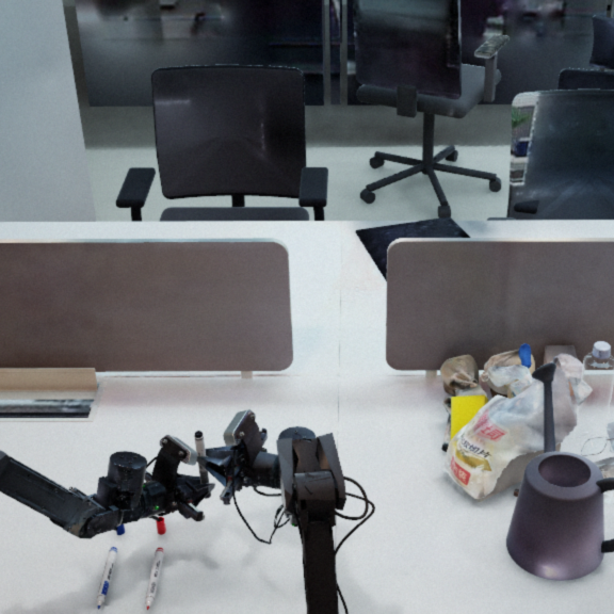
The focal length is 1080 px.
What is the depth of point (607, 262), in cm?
220.1
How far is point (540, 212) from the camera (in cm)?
326.6
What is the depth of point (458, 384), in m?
2.237
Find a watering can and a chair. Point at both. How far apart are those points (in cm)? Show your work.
Watering can: at (568, 497), depth ≈ 178.4 cm
Chair: at (255, 156), depth ≈ 354.4 cm
Difference in the image plane ≈ 106.9 cm
Depth difference = 354.4 - 178.4 = 176.0 cm
Total distance = sqrt(difference in the image plane^2 + depth difference^2) = sqrt(106.9^2 + 176.0^2) = 205.9 cm
